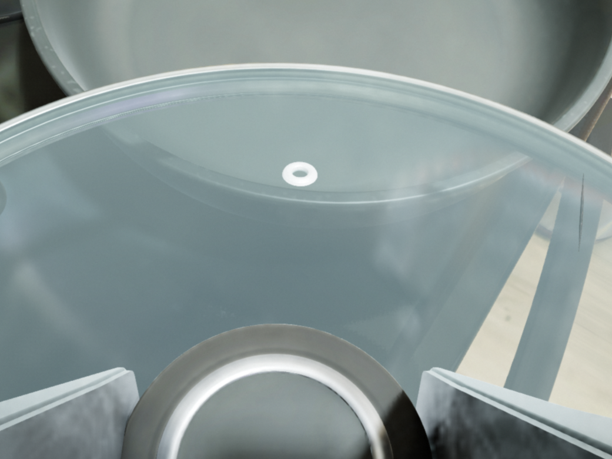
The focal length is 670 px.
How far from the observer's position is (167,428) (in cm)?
9.5

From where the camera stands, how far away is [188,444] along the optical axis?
9.4 cm

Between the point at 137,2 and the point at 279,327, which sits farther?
the point at 137,2

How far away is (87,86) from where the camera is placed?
0.298 m

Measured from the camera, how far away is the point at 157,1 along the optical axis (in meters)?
0.352

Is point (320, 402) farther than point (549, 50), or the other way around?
point (549, 50)

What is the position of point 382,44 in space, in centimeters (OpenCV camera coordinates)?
(3.9, -9.5, 34.9)

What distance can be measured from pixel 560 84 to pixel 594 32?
0.085ft

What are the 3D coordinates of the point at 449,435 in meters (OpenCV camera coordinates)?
(0.019, 0.027, 0.087)

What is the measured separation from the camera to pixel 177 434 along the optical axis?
0.094m

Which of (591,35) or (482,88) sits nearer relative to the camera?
(591,35)

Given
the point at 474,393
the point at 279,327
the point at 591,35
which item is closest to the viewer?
the point at 474,393

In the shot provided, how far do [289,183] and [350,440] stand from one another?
78mm

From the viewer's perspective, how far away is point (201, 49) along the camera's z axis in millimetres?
340

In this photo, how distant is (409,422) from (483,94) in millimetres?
266

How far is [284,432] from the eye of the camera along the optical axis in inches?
3.72

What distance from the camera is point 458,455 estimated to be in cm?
8.3

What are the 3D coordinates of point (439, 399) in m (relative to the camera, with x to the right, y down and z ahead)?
(0.018, 0.023, 0.092)

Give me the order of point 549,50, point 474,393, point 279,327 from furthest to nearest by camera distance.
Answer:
1. point 549,50
2. point 279,327
3. point 474,393

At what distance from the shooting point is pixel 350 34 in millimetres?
351

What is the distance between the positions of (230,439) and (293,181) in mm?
78
